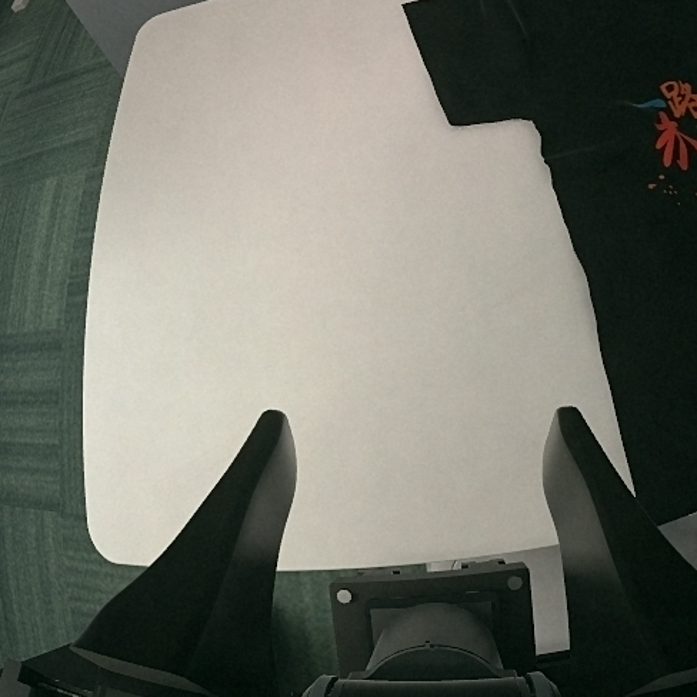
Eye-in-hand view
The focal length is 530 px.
Input: is the camera less than 0.99 metres away from the spot at pixel 12,283
Output: No.
Input: How far into the scene is the spot at pixel 497,149, counting from the camera? Tell me briefly.
Output: It's roughly 0.414 metres from the lens.
Input: I'd like to know the distance between the spot at pixel 640,40 and the spot at pixel 7,269. Tell me briefly.
Output: ~1.721 metres
Input: Work out how far the spot at pixel 7,269 is from the camera's viewpoint. Tell me briefly.
Output: It's about 1.434 metres away.
Input: Which is closer: the spot at pixel 237,644, the spot at pixel 640,40? Tell me briefly.
Output: The spot at pixel 237,644 is closest.
Input: How far from the spot at pixel 237,644 is the spot at pixel 366,264? Tell me briefly.
Output: Estimated: 0.347 metres.
Input: Tell me the distance between the camera and the spot at pixel 104,542. Tell me briefly.
Output: Estimated at 0.407 metres.
Input: How much distance separates the camera from the spot at pixel 366,264? Tell me briefly.
Output: 0.413 metres, roughly.
